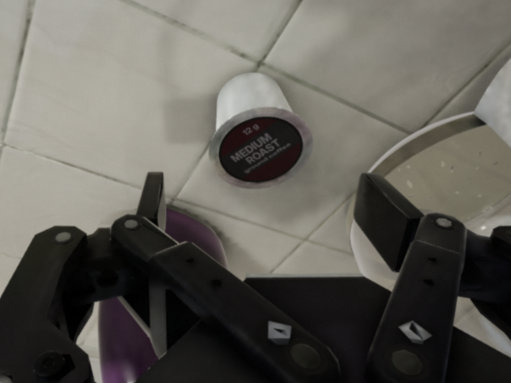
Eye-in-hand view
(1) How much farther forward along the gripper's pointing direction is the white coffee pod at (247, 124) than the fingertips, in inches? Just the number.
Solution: 0.6
